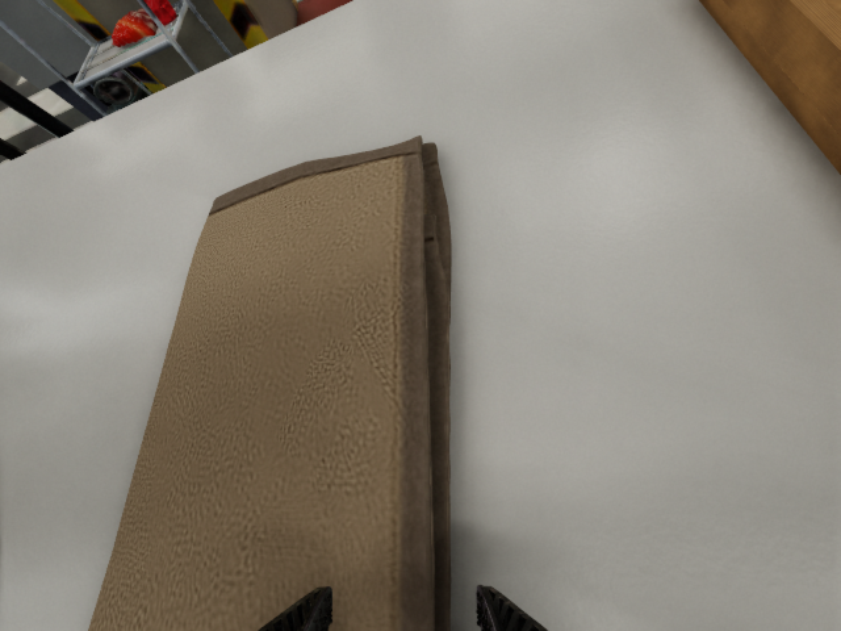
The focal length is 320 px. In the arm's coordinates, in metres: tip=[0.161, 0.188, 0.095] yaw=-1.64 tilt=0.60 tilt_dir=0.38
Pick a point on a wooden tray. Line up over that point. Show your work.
Wooden tray: pixel (791, 96)
Going straight down, the gripper lands at: (408, 578)
Error right in the picture ≈ 0.169 m
Error up in the picture ≈ 0.182 m
Picture right, in the arm's axes = (cos(yaw), sin(yaw)) = (cos(-1.64), sin(-1.64)) = (-0.069, -0.998)
Picture up, in the arm's axes = (-sin(yaw), cos(yaw)) = (0.998, -0.069)
Move = error right × picture right + error up × picture up = 0.169 × (-0.069, -0.998) + 0.182 × (0.998, -0.069) = (0.170, -0.181) m
Target = tip + move = (0.161, 0.188) + (0.170, -0.181) = (0.331, 0.007) m
Length of the move = √(0.170² + (-0.181)²) = 0.248 m
Lined up before the move (within 0.02 m)? 0.248 ≥ 0.02, so no
